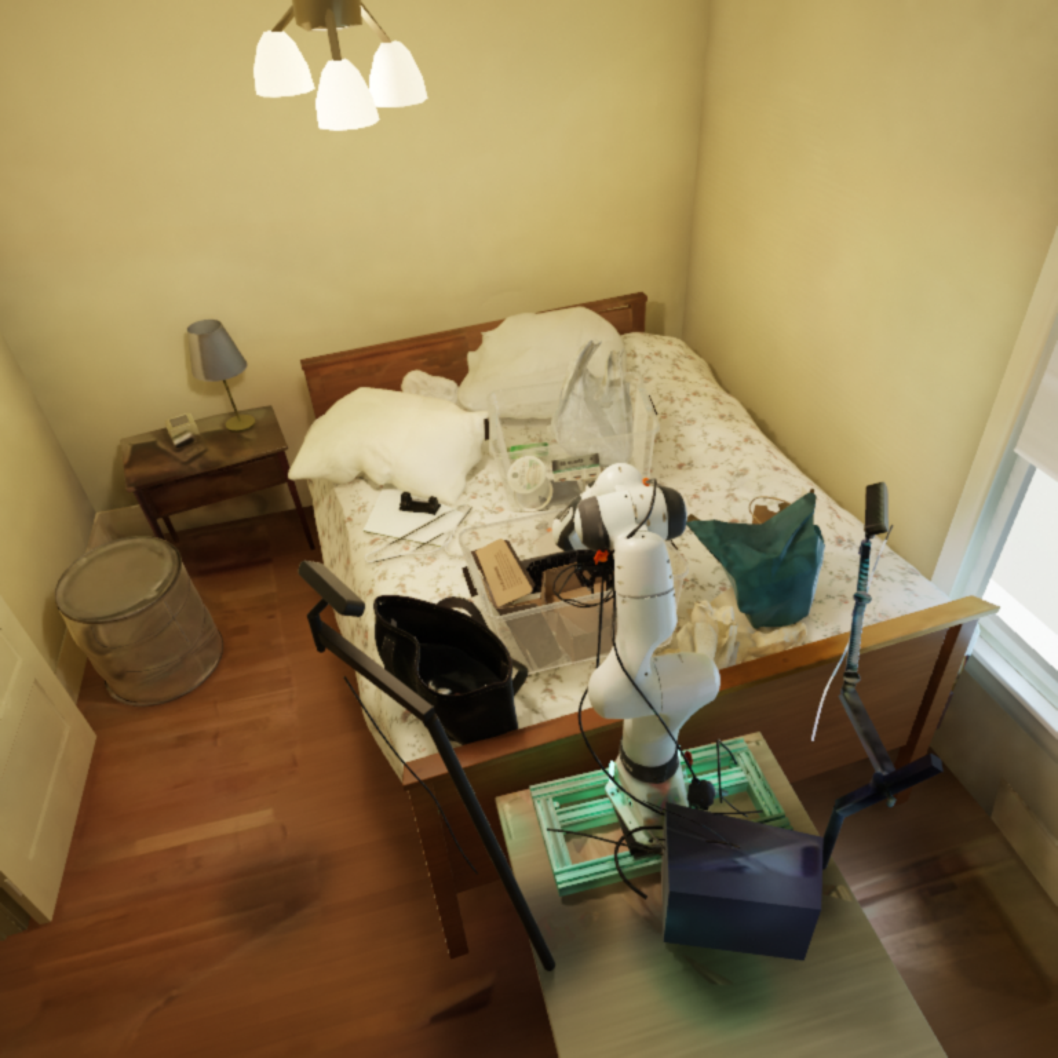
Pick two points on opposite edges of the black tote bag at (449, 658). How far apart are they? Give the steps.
True size ~ 44.8 cm
Edge pixels: (391, 595), (515, 729)
Size in the image = sqrt((515 - 391)**2 + (729 - 595)**2) = 183 px
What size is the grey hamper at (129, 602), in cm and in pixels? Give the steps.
True size ~ 65.3 cm
Edge pixels: (100, 545), (178, 698)
Size in the image = sqrt((178 - 100)**2 + (698 - 545)**2) = 172 px
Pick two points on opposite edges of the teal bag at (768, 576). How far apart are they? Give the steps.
True size ~ 34.7 cm
Edge pixels: (749, 503), (781, 626)
Size in the image = sqrt((781 - 749)**2 + (626 - 503)**2) = 127 px
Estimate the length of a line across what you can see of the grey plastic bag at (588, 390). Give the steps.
True size ~ 23.2 cm
Edge pixels: (559, 393), (629, 388)
Size in the image = sqrt((629 - 559)**2 + (393 - 388)**2) = 70 px
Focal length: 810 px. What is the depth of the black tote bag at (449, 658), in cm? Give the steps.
Depth = focal length * true size / size in the image = 810 * 44.8 / 183 = 198.3 cm
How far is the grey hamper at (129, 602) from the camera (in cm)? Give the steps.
Depth = focal length * true size / size in the image = 810 * 65.3 / 172 = 307.5 cm
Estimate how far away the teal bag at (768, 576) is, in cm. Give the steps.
Depth = focal length * true size / size in the image = 810 * 34.7 / 127 = 221.3 cm
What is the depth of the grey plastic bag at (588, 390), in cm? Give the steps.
Depth = focal length * true size / size in the image = 810 * 23.2 / 70 = 268.5 cm
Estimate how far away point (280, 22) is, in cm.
134.9
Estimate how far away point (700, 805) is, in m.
1.61
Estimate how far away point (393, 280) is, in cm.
343.5
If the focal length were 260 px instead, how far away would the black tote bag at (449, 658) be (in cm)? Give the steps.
Depth = focal length * true size / size in the image = 260 * 44.8 / 183 = 63.7 cm
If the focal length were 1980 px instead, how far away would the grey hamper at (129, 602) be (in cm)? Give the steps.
Depth = focal length * true size / size in the image = 1980 * 65.3 / 172 = 751.7 cm
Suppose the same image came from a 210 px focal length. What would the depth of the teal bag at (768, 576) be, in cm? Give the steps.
Depth = focal length * true size / size in the image = 210 * 34.7 / 127 = 57.4 cm
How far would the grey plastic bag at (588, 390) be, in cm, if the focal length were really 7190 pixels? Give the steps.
Depth = focal length * true size / size in the image = 7190 * 23.2 / 70 = 2383.0 cm
